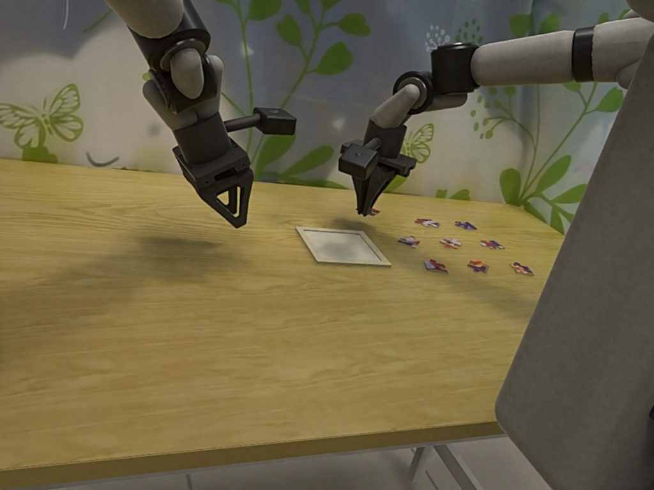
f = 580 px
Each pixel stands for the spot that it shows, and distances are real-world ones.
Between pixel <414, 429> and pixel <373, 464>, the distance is 106.4 centimeters.
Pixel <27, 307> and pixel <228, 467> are 24.0 centimeters apart.
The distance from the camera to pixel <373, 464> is 149.6 centimeters.
